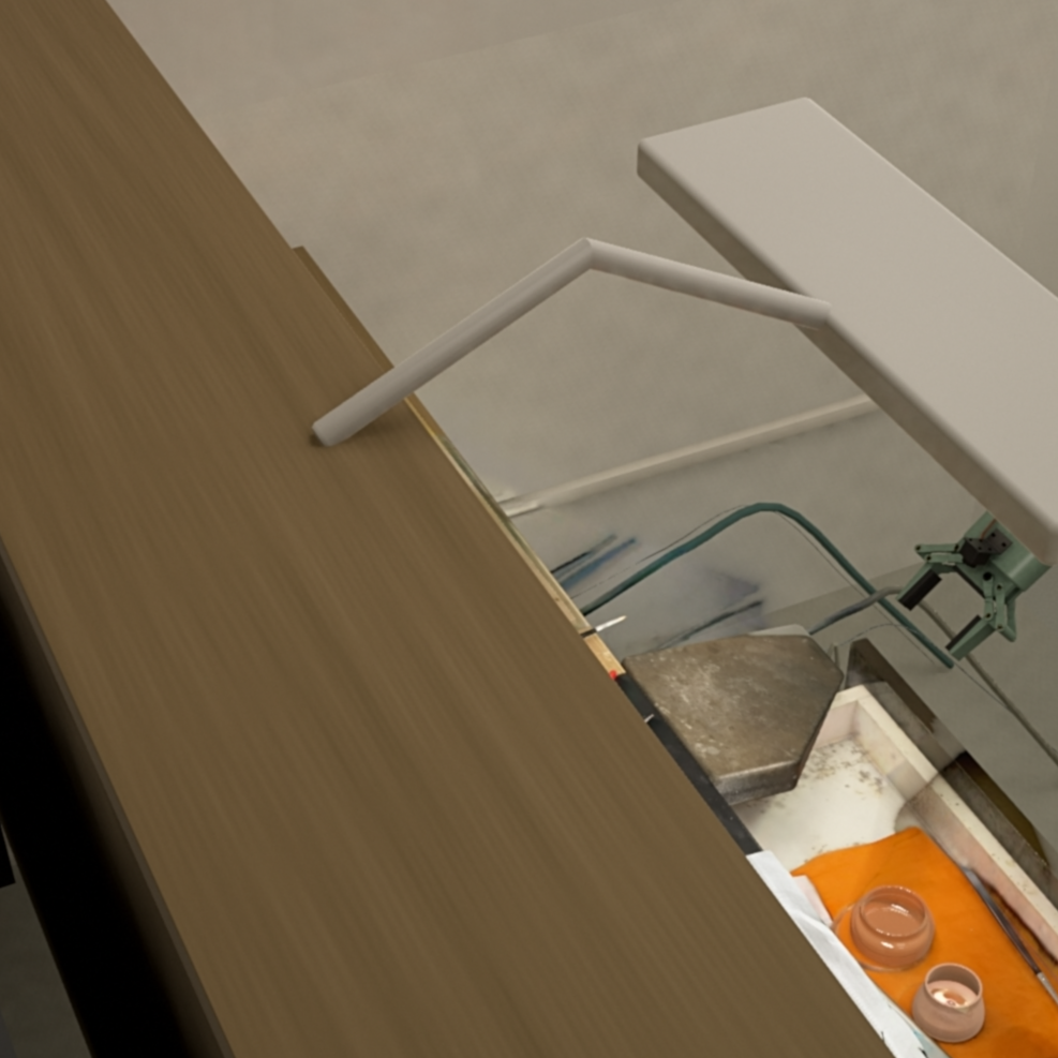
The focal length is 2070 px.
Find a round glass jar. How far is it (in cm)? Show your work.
Location: (908, 929)
Edge pixels: (850, 925), (934, 925)
Apparent size = 934 - 850 = 84 px
Physical size ≈ 7.7 cm
Distance from the camera = focal length * physical size / apparent size = 2070 * 7.7 / 84 = 189.8 cm
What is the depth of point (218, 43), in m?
2.348
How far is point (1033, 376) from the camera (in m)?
1.213
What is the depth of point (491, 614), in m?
1.063
